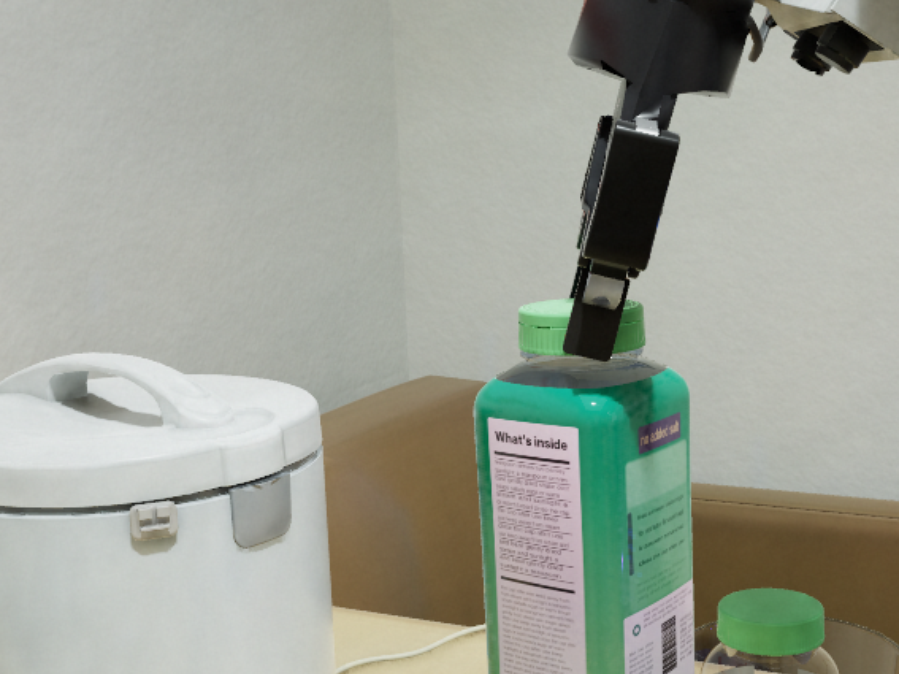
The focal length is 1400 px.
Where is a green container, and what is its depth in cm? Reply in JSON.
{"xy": [627, 608], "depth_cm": 61.7}
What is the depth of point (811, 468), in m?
1.834
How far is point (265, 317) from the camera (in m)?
1.749
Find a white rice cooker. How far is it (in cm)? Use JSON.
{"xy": [148, 647], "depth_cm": 86.4}
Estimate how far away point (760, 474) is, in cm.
186.7
